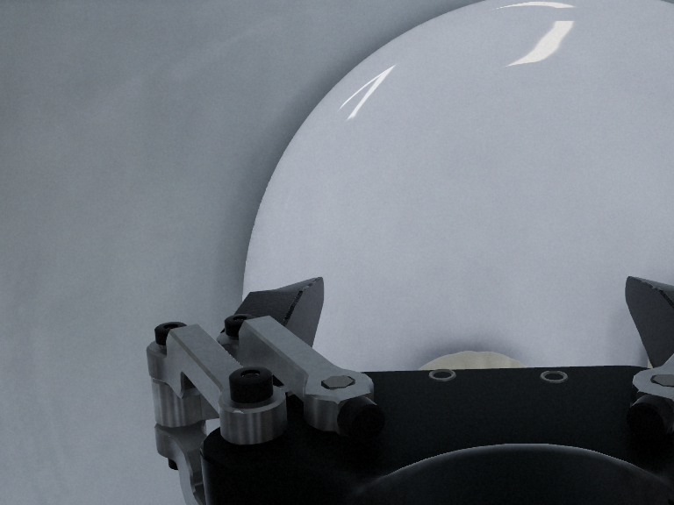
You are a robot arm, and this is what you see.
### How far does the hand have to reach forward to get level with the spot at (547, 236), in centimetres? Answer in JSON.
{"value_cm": 15.1}

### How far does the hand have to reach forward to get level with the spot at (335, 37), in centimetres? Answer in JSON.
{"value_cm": 22.0}

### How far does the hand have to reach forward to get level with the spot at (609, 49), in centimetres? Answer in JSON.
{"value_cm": 19.9}

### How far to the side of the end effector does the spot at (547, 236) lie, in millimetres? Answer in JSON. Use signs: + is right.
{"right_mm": 42}

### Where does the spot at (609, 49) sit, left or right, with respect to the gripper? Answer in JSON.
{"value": "right"}

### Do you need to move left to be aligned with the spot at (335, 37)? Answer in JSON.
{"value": true}

